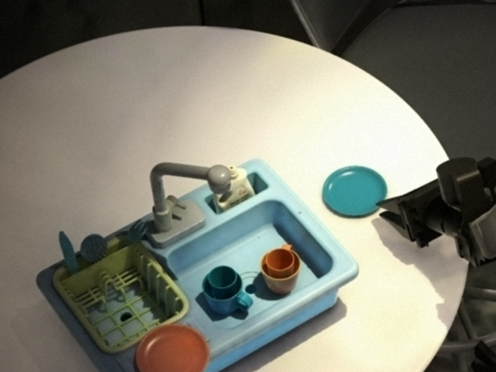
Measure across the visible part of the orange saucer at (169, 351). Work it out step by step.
Actual span ~ 10.0 cm
Edge pixels: (135, 355), (209, 355)
Span in the image = 209 - 135 = 74 px
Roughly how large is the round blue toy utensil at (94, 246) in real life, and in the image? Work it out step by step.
Actual span ~ 4.1 cm
Edge pixels: (83, 258), (104, 238)
Span in the image = sqrt((104 - 83)**2 + (258 - 238)**2) = 29 px
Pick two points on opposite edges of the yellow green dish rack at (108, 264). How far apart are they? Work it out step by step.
Actual span ~ 14.3 cm
Edge pixels: (80, 323), (159, 264)
Span in the image = sqrt((159 - 80)**2 + (323 - 264)**2) = 99 px
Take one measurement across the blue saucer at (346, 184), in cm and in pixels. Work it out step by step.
Actual span ~ 10.0 cm
Edge pixels: (322, 190), (387, 190)
Span in the image = 387 - 322 = 65 px
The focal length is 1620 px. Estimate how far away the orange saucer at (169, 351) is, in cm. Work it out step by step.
Depth = focal length * actual span / span in the image = 1620 * 10.0 / 74 = 218.9 cm
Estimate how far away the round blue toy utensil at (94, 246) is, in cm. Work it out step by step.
Depth = focal length * actual span / span in the image = 1620 * 4.1 / 29 = 229.0 cm
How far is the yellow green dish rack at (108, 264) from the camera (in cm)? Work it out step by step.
Depth = focal length * actual span / span in the image = 1620 * 14.3 / 99 = 234.0 cm
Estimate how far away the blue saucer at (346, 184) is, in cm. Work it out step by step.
Depth = focal length * actual span / span in the image = 1620 * 10.0 / 65 = 249.2 cm
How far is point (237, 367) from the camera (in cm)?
231.9
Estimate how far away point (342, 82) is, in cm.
267.0
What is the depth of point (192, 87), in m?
2.680
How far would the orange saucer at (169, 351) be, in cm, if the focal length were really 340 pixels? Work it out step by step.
Depth = focal length * actual span / span in the image = 340 * 10.0 / 74 = 45.9 cm
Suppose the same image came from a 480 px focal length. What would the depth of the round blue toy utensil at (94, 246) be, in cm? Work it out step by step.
Depth = focal length * actual span / span in the image = 480 * 4.1 / 29 = 67.9 cm
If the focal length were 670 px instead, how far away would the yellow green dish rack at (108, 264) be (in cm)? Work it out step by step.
Depth = focal length * actual span / span in the image = 670 * 14.3 / 99 = 96.8 cm
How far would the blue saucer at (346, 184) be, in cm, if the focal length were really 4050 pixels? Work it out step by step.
Depth = focal length * actual span / span in the image = 4050 * 10.0 / 65 = 623.1 cm
